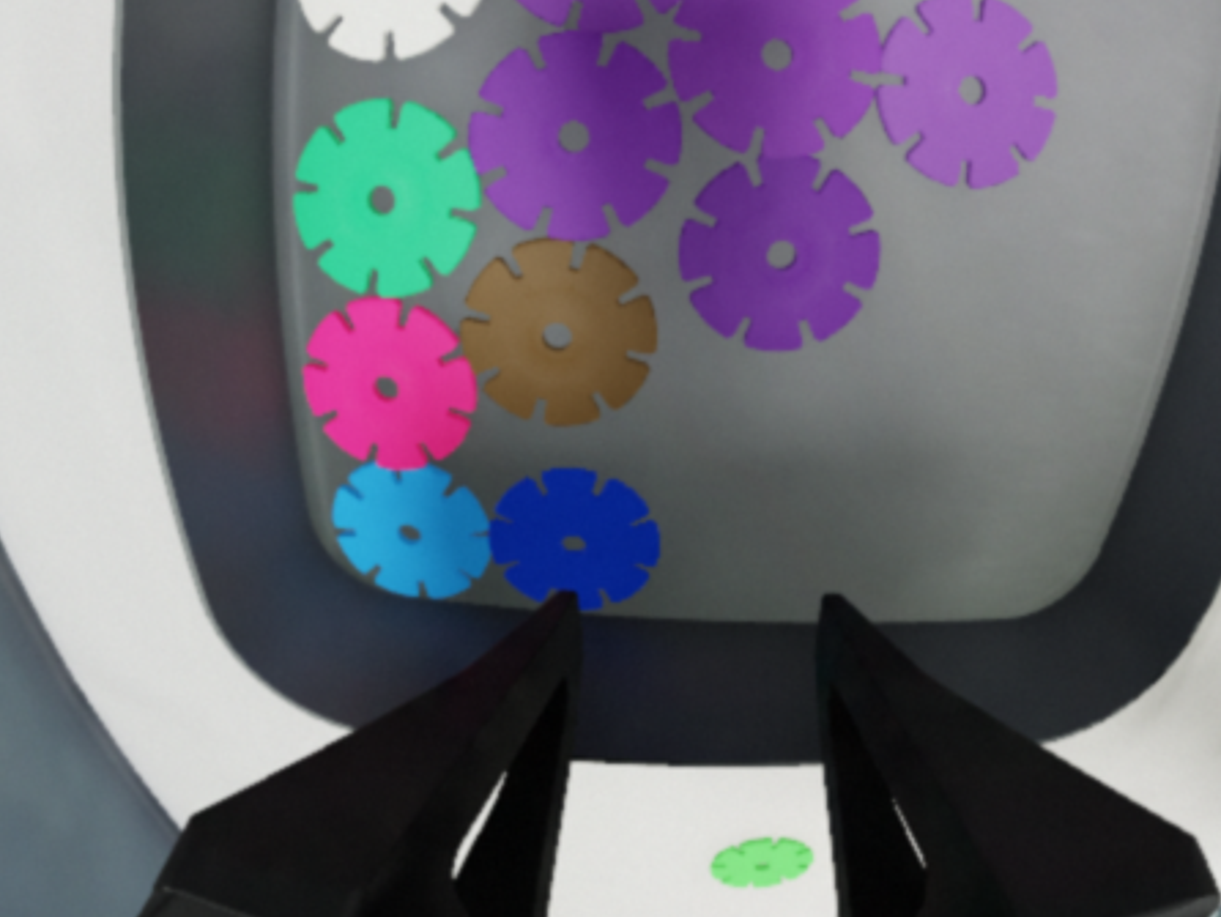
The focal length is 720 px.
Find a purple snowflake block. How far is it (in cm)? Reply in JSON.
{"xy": [704, 244], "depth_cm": 11.1}
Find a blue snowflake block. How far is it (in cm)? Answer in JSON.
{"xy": [622, 505], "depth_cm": 12.9}
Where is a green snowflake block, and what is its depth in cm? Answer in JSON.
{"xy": [403, 157], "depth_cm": 10.2}
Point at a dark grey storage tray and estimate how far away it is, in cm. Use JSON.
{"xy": [1186, 154], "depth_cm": 10.8}
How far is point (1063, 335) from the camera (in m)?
0.122
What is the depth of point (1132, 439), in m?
0.132
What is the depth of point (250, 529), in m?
0.109
